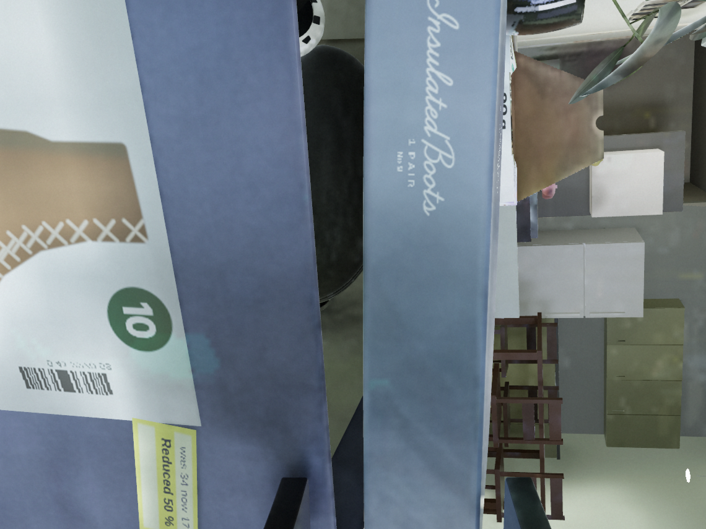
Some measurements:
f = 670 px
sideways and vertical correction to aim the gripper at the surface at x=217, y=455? Left 0.054 m; up 0.012 m
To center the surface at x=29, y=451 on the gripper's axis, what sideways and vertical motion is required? Left 0.115 m; up 0.007 m
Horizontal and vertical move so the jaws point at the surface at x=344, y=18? Left 0.036 m; up 0.182 m
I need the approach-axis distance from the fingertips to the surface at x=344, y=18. About 0.286 m
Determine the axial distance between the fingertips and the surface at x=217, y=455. About 0.005 m
